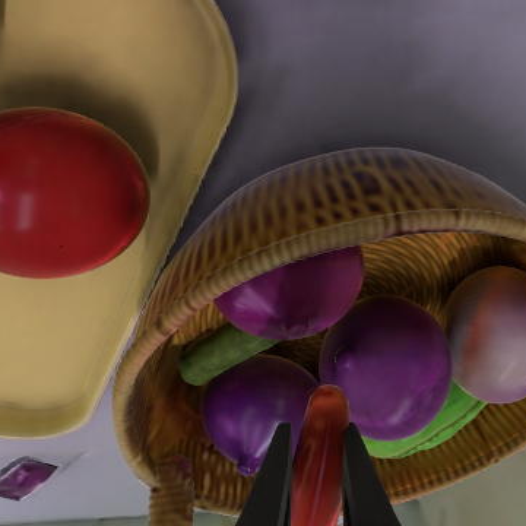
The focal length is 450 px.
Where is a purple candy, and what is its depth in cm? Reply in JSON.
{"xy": [12, 487], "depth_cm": 36.5}
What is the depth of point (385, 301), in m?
0.249
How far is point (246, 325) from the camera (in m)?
0.203
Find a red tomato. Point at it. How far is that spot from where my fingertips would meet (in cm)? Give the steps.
Where the fingertips would meet: pixel (316, 435), depth ≈ 12.1 cm
Red tomato: pixel (21, 189), depth ≈ 14.9 cm
Ahead = object depth - fingertip depth = 14.9 - 12.1 = 2.8 cm
Right of the fingertips ≈ -9.8 cm
Down from the fingertips ≈ -7.1 cm
Total distance = √(ahead² + right² + down²) = √(2.8² + (-9.8)² + (-7.1)²) = 12.4 cm
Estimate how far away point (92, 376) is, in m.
0.293
